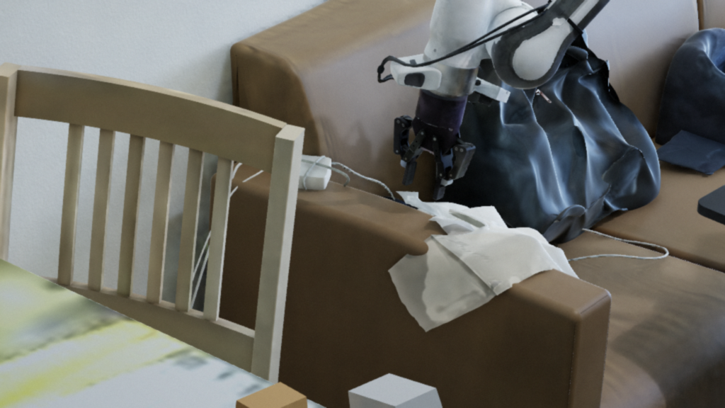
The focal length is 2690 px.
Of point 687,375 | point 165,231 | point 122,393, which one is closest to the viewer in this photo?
point 122,393

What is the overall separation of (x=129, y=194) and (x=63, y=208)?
10.3cm

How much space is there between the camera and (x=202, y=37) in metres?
4.260

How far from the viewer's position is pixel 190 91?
14.041ft

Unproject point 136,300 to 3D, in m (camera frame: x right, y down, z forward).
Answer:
(-0.320, 0.137, 3.814)

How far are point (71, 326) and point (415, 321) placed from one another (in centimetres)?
98.1

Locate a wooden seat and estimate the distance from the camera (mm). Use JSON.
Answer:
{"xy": [153, 110], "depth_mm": 3711}

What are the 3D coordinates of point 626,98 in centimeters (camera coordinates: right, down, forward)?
(49.0, -19.7, 500.5)

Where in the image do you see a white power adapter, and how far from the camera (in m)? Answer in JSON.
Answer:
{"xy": [317, 170], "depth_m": 4.249}

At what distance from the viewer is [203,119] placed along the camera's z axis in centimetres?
368.7

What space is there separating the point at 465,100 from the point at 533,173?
1.097 feet

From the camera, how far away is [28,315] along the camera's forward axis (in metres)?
3.273

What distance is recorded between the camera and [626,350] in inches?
171.04

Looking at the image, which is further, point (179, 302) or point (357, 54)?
point (357, 54)

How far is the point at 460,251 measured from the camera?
4.045 m

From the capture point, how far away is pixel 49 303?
130.04 inches

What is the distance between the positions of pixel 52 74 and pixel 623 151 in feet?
4.431

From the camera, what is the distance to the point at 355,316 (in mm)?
4209

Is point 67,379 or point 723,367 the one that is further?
point 723,367
